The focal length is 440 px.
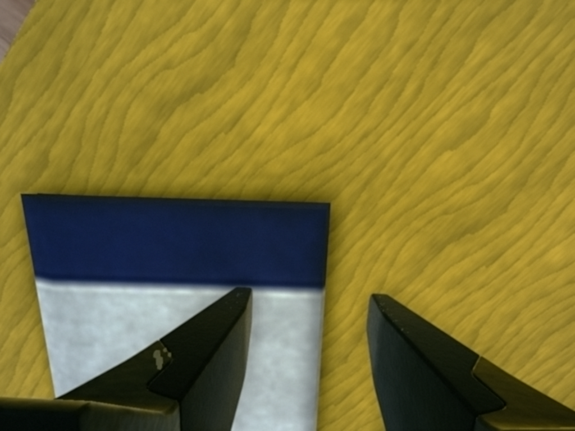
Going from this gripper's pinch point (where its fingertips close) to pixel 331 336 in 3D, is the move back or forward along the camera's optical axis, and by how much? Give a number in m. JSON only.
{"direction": "forward", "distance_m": 0.024}

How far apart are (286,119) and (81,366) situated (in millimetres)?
91

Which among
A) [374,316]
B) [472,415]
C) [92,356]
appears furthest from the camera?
[92,356]

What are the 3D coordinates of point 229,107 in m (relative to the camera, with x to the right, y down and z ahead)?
(-0.015, -0.027, 0.111)

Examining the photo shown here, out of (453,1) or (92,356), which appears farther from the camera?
(92,356)

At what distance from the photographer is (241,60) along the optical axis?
0.353 ft

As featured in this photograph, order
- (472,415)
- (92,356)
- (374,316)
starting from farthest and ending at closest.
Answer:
(92,356) → (374,316) → (472,415)

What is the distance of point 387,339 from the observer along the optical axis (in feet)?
0.29

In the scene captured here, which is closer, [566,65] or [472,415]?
[472,415]

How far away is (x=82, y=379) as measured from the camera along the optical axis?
0.419ft

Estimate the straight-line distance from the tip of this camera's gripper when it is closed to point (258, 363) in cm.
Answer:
2.8

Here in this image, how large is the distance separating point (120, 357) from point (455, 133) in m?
0.11

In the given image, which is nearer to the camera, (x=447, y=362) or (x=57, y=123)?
(x=447, y=362)

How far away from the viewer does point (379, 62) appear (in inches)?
4.24

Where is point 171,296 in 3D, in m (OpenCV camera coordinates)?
(-0.031, 0.022, 0.119)

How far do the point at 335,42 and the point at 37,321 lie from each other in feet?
0.38

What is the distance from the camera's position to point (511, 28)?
0.10 meters

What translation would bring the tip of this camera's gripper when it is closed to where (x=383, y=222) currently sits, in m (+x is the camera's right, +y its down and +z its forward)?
(0.021, -0.022, 0.012)

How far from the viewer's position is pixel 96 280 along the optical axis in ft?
0.39

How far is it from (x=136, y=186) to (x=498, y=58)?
0.10m

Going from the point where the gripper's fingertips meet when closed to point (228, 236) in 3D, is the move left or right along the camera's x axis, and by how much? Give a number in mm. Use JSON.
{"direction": "left", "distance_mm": 21}

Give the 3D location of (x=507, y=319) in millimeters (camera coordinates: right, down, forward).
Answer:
(66, 31, 131)

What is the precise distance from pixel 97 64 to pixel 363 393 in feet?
0.40

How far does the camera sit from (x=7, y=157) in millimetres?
116

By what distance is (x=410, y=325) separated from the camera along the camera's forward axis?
0.09 m

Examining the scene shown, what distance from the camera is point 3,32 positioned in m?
0.20

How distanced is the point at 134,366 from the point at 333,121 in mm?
75
